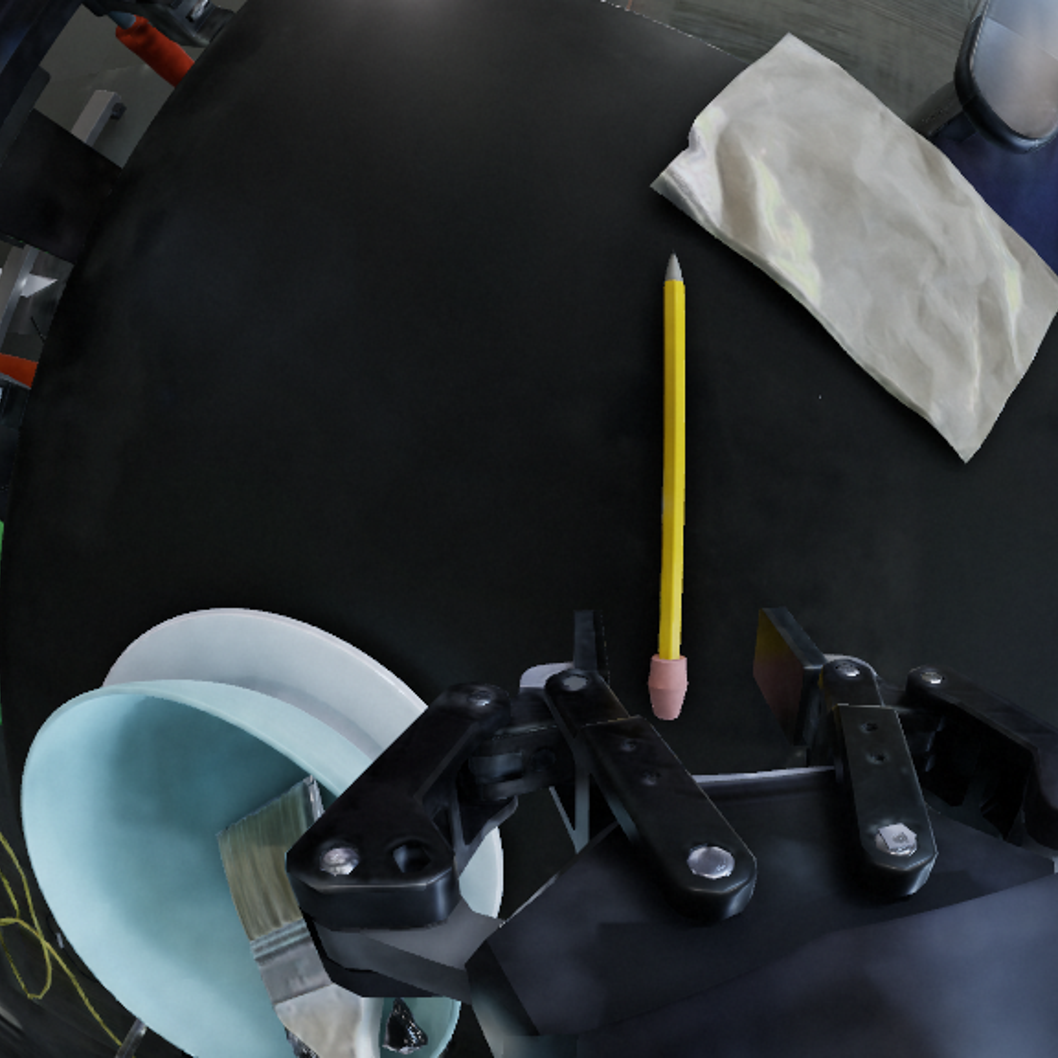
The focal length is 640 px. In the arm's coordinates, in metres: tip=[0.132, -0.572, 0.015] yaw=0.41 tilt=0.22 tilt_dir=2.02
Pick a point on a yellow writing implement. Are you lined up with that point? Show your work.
Yellow writing implement: pixel (667, 676)
Spot straight below the gripper: (656, 607)
Error right in the picture ≈ 0.002 m
Error up in the picture ≈ -0.020 m
Picture right, in the arm's axes = (cos(yaw), sin(yaw)) = (cos(0.41), sin(0.41)) = (0.917, 0.399)
Picture up, in the arm's axes = (-sin(yaw), cos(yaw)) = (-0.399, 0.917)
Move = error right * picture right + error up * picture up = 0.002 * (0.917, 0.399) + (-0.020) * (-0.399, 0.917) = (0.010, -0.018) m
Goal = tip + move = (0.132, -0.572) + (0.010, -0.018) = (0.142, -0.590) m
Length of the move = sqrt(0.010^2 + (-0.018)^2) = 0.021 m
Lined up (within 0.02 m)? 0.021 >= 0.02, so no
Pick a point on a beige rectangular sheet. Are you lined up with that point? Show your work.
Beige rectangular sheet: pixel (832, 171)
Spot straight below the gripper: (656, 607)
Error right in the picture ≈ 0.071 m
Error up in the picture ≈ 0.164 m
Picture right, in the arm's axes = (cos(yaw), sin(yaw)) = (cos(0.41), sin(0.41)) = (0.917, 0.399)
Picture up, in the arm's axes = (-sin(yaw), cos(yaw)) = (-0.399, 0.917)
Move = error right * picture right + error up * picture up = 0.071 * (0.917, 0.399) + 0.164 * (-0.399, 0.917) = (0.000, 0.179) m
Goal = tip + move = (0.132, -0.572) + (0.000, 0.179) = (0.132, -0.393) m
Length of the move = sqrt(0.000^2 + 0.179^2) = 0.179 m
Lined up (within 0.02 m)? 0.179 >= 0.02, so no
